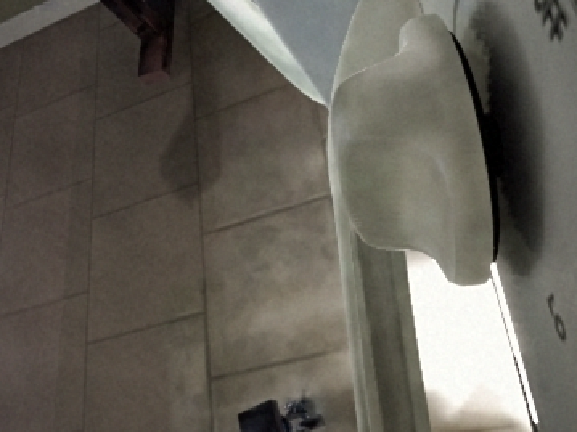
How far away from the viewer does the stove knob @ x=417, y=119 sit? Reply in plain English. Looks like 3.1 inches.
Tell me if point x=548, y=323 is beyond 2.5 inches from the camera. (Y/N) Y
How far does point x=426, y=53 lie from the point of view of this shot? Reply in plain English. Around 3.2 inches.
